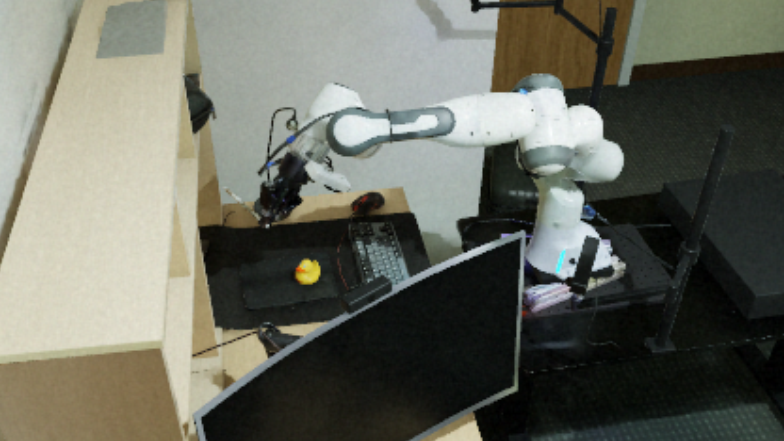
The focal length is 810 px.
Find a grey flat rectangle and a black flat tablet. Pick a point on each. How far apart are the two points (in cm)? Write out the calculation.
Grey flat rectangle: pixel (136, 27), depth ≈ 182.9 cm
Black flat tablet: pixel (283, 287), depth ≈ 220.2 cm
Difference across the image ≈ 72.2 cm
Depth difference = 220.2 - 182.9 = 37.3 cm
Total distance = √(difference across the image² + depth difference²) = √(72.2² + 37.3²) = 81.3 cm
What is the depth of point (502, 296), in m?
1.610
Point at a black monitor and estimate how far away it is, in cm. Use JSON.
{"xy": [398, 368], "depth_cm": 154.7}
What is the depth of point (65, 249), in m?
1.242
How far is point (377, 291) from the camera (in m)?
1.410
